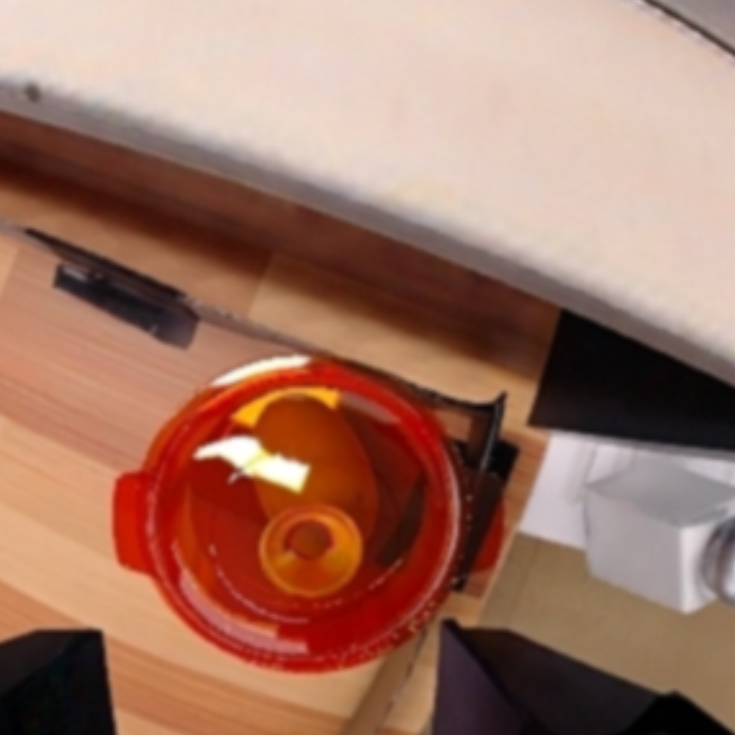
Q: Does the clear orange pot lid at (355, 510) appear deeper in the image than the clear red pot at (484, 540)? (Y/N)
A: N.
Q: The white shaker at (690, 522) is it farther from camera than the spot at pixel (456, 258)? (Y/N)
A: Y.
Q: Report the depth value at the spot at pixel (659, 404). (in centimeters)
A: 12.1 centimeters.
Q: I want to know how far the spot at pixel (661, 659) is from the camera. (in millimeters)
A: 304 millimeters.
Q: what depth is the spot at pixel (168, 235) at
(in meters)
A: 0.178 meters.
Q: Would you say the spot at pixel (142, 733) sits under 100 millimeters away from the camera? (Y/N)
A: N.
